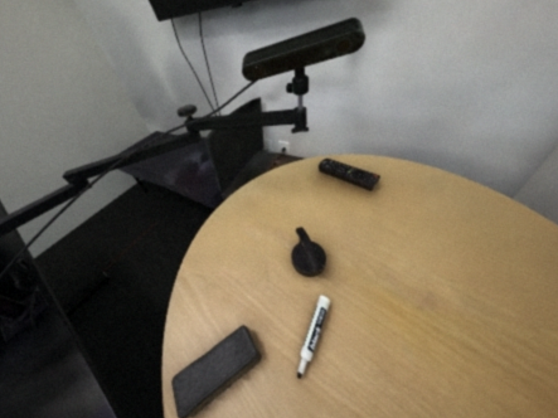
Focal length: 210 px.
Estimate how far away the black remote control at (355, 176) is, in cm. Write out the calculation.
Physical size ≈ 15.6 cm
Opposite edges: (318, 164), (376, 183)
Size in pixels = sqrt((376 - 318)^2 + (183 - 164)^2) = 61 px
Distance from the camera = focal length * physical size / size in pixels = 210 * 15.6 / 61 = 53.7 cm
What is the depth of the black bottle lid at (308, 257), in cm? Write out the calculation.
Physical size ≈ 8.0 cm
Opposite edges: (308, 235), (308, 276)
Size in pixels = 276 - 235 = 41 px
Distance from the camera = focal length * physical size / size in pixels = 210 * 8.0 / 41 = 41.0 cm
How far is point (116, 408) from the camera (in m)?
0.307
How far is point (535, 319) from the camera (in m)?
0.301
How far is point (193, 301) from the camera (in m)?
0.402
